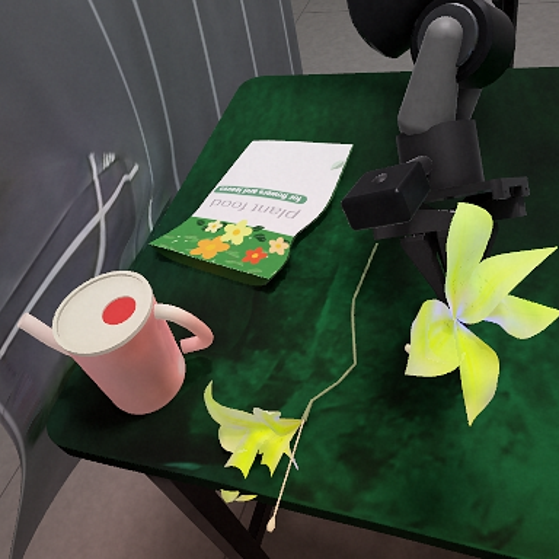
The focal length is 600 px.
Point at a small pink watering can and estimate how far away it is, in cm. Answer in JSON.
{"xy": [130, 350], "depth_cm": 53.9}
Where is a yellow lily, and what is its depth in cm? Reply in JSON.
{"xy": [475, 300], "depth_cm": 39.0}
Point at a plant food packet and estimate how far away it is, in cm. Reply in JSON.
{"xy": [270, 207], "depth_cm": 74.5}
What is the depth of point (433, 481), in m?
0.507
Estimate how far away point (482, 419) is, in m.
0.531
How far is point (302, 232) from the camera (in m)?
0.733
